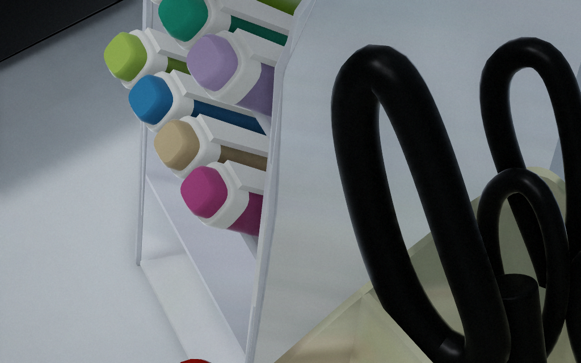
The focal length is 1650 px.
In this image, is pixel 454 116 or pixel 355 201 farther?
pixel 454 116

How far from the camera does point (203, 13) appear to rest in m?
0.380

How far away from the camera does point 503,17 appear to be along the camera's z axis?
1.280 ft

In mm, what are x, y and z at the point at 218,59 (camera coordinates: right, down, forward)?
(-16, -27, 369)

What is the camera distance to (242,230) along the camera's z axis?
41.8 centimetres

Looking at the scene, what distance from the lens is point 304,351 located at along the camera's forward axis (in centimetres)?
38.5

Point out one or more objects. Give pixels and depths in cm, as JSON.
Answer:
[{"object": "lilac highlighter", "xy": [225, 57], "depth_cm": 37.0}, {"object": "black-handled scissors", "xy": [479, 295], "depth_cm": 36.3}]

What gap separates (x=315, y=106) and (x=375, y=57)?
0.139ft

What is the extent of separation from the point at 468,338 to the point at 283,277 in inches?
2.82

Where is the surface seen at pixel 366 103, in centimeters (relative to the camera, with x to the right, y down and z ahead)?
(1.6, -1.6, 34.9)

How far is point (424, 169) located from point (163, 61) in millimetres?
112

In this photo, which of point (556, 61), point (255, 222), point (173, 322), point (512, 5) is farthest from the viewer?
point (173, 322)

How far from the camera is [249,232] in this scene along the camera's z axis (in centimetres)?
42.0

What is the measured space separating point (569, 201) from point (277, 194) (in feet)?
0.232

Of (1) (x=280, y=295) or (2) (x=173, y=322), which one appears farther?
(2) (x=173, y=322)

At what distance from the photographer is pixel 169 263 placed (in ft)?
1.736

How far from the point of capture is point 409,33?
0.379 metres

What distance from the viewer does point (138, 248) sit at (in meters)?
0.524
